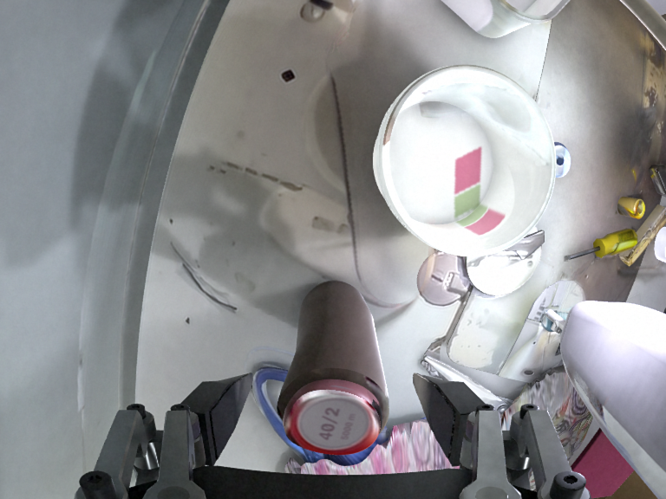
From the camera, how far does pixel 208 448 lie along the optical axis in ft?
0.293

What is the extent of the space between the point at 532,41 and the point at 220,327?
328 millimetres

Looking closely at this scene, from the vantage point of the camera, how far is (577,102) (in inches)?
8.19

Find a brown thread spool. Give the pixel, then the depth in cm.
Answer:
(336, 372), 12.5 cm

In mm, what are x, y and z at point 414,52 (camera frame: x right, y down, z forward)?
(55, -135, 204)

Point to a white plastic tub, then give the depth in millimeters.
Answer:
(450, 138), 214 millimeters

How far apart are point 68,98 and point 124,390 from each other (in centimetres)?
39.7

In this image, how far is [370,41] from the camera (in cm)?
20.2

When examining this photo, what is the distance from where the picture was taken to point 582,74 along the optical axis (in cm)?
20.2

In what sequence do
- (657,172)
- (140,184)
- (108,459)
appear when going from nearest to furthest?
(108,459), (657,172), (140,184)

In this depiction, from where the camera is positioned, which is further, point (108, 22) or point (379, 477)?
point (108, 22)

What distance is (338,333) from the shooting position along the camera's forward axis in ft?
0.505

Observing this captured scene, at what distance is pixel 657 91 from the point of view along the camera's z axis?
0.200 meters

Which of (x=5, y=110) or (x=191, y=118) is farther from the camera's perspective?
(x=191, y=118)

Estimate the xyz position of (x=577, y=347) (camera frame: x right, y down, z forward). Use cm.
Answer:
(15.2, 6.1, 16.9)

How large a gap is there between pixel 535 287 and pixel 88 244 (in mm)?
375

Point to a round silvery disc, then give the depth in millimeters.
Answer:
(487, 275), 232 millimeters

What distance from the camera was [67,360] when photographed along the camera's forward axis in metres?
0.242

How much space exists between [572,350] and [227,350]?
247mm

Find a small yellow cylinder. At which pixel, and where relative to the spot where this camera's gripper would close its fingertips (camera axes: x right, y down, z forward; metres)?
(638,205), offset (0.254, -0.096, 0.052)

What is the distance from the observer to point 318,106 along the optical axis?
0.213 meters
